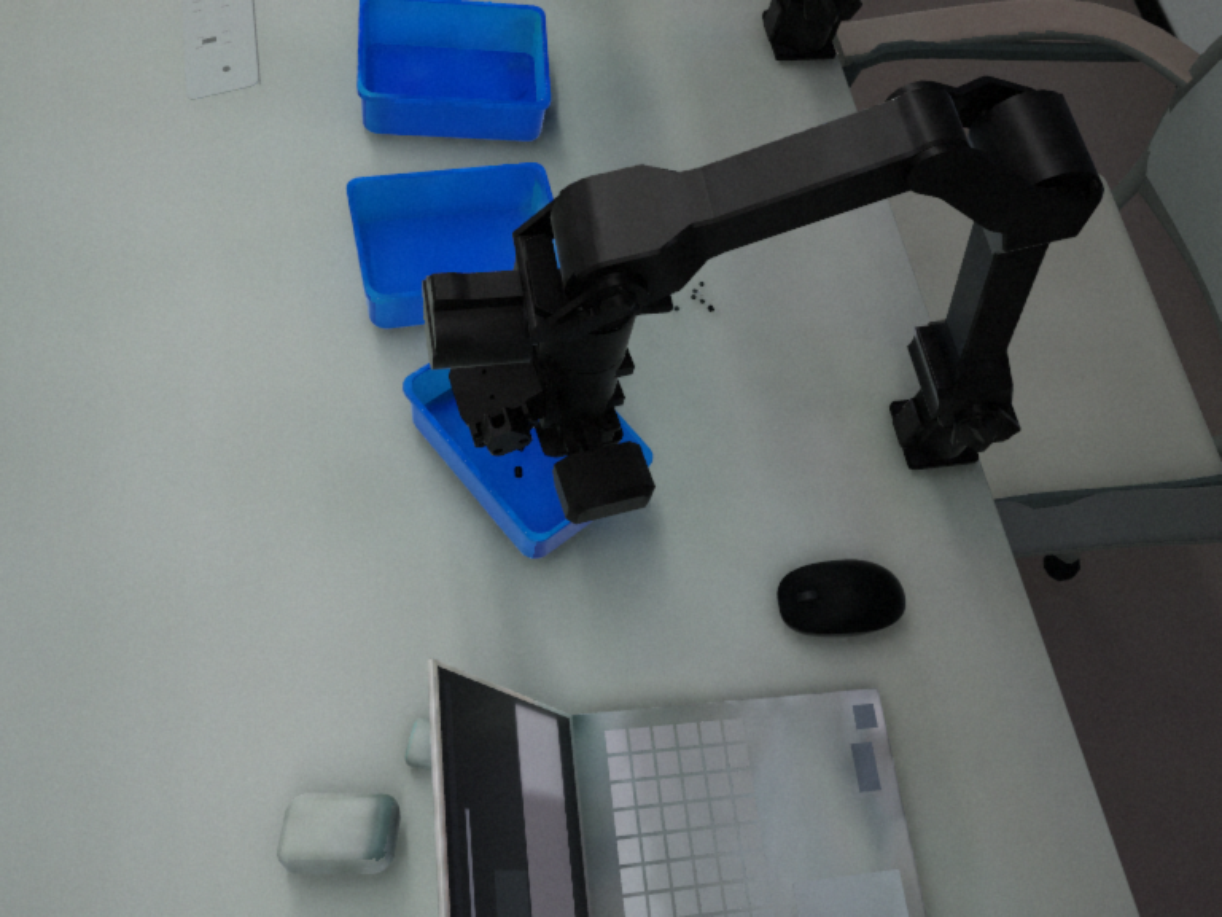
the black computer mouse at (x=869, y=594) tip-to-tip length (centimetres): 9.8
est. length of the white case at (x=309, y=830) (centimetres): 7.4
Distance (the blue plastic bin at (x=467, y=69), the white case at (x=309, y=830)) (centimetres): 71.1
the white case at (x=309, y=830) vs the black computer mouse at (x=869, y=594) closest: white case
grip width for the black computer mouse at (x=869, y=594) (centimetres): 6.2
the white case at (x=309, y=830) est. width (centimetres): 5.1
